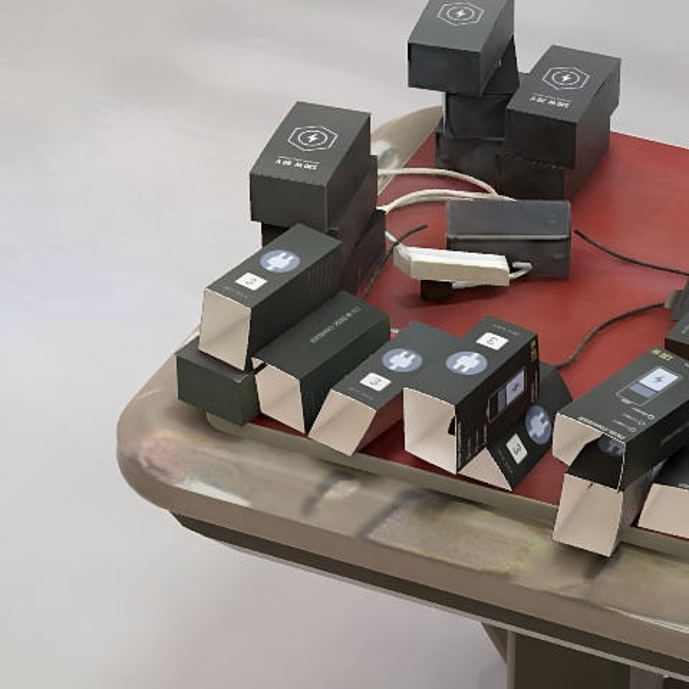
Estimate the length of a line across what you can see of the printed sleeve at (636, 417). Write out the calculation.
Actual size ≈ 11.6 cm
Opposite edges: (608, 377), (665, 458)
Size in pixels = √((665 - 608)² + (458 - 377)²) = 99 px
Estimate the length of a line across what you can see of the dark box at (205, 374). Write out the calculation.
Actual size ≈ 10.9 cm
Opposite edges: (176, 362), (258, 397)
Size in pixels = √((258 - 176)² + (397 - 362)²) = 89 px
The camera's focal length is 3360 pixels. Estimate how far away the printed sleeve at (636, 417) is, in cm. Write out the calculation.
Depth = focal length · actual size / size in pixels = 3360 · 11.6 / 99 = 393.7 cm
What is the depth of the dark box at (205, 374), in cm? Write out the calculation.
Depth = focal length · actual size / size in pixels = 3360 · 10.9 / 89 = 411.5 cm
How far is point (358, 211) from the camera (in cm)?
430.1
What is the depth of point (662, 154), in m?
4.64
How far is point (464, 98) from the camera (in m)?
4.50
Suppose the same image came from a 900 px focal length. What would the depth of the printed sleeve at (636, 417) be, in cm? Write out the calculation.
Depth = focal length · actual size / size in pixels = 900 · 11.6 / 99 = 105.5 cm
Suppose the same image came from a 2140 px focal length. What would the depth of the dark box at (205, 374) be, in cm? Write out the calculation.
Depth = focal length · actual size / size in pixels = 2140 · 10.9 / 89 = 262.1 cm
